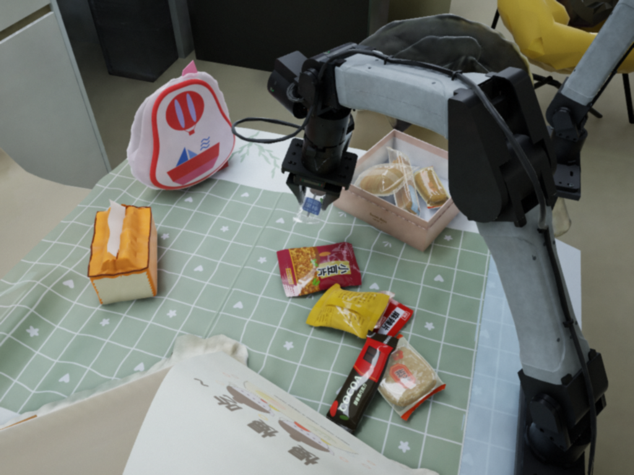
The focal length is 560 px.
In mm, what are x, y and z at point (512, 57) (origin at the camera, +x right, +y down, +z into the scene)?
(451, -416, 1287)

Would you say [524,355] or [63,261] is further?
[63,261]

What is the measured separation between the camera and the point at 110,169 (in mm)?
2154

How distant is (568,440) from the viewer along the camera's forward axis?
616 mm

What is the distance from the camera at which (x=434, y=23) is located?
1.32 m

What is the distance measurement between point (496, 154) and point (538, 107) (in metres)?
0.08

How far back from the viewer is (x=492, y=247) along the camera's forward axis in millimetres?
578

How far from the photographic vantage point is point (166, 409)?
1.737ft

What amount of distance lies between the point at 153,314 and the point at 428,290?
432 millimetres

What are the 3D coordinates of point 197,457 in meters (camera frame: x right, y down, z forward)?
(-0.105, 0.194, 0.492)

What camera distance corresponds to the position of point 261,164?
3.694 feet

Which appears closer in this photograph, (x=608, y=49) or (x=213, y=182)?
(x=608, y=49)

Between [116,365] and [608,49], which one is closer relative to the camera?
[116,365]

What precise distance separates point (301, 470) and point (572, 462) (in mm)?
366

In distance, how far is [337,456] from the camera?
22.70 inches

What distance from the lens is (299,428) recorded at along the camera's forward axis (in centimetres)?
61.1

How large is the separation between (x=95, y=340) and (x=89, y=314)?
0.185 feet
